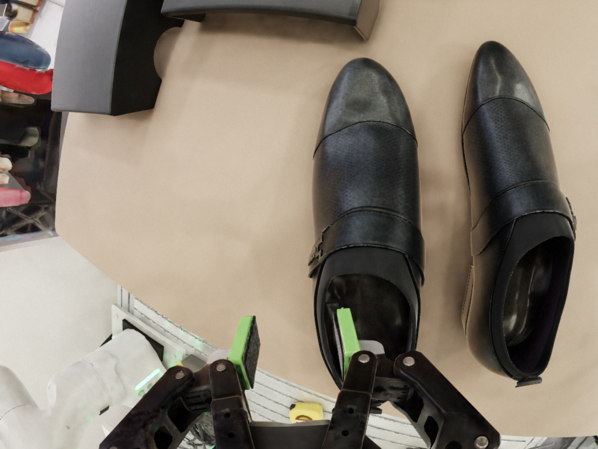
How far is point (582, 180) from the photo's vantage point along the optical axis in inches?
6.60

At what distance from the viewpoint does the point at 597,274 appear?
167mm

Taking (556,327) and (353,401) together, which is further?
(556,327)

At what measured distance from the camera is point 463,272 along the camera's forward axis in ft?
0.716

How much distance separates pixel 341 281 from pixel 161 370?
0.502m

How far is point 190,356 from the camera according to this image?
48.6 centimetres

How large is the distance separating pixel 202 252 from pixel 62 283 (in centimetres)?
141.8

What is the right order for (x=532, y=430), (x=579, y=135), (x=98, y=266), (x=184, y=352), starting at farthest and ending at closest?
(x=184, y=352), (x=98, y=266), (x=532, y=430), (x=579, y=135)

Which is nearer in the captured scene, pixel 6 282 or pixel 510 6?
pixel 510 6

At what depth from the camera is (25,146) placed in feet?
2.490

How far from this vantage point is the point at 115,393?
0.369 m

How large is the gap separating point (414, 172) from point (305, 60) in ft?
0.520

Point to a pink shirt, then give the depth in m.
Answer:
(10, 198), 0.673 m

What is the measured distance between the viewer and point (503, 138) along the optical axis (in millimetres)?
146

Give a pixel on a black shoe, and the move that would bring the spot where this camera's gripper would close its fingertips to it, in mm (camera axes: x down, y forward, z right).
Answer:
(515,282), offset (-10, 21, 180)

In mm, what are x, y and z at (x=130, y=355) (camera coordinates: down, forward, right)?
(268, 445, -346)

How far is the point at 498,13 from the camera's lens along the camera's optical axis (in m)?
0.171

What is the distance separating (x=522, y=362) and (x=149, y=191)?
0.431 metres

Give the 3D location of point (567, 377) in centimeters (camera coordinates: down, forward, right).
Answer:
(18.8, 18.1, 33.0)
